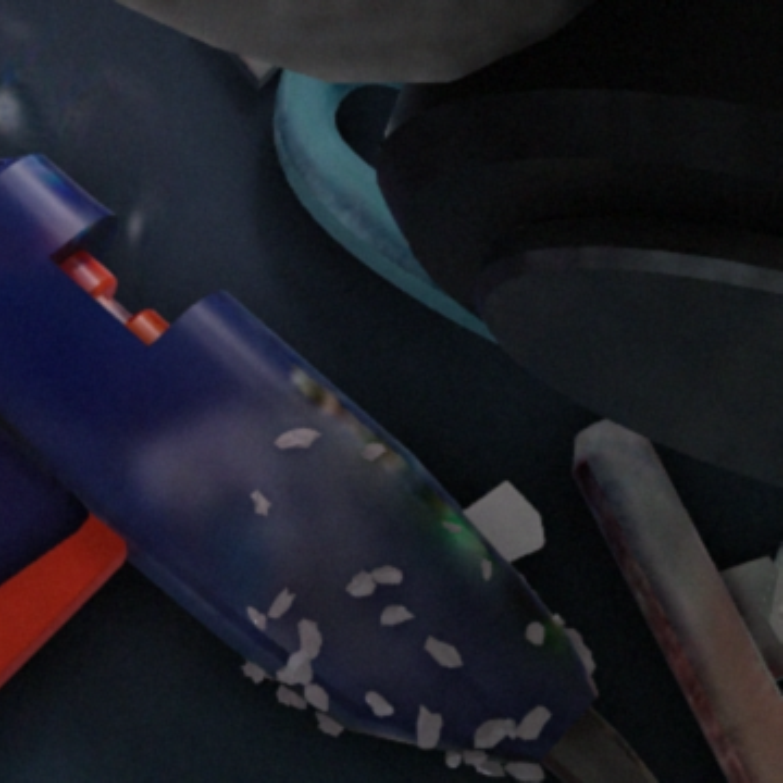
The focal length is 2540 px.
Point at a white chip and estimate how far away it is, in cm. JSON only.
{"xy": [505, 523], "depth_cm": 31.9}
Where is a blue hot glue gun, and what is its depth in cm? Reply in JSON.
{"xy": [140, 442], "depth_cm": 31.6}
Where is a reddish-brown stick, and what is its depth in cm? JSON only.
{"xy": [738, 723], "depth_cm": 32.1}
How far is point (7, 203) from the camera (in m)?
0.33
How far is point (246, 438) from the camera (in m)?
0.31
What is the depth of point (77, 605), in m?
0.32
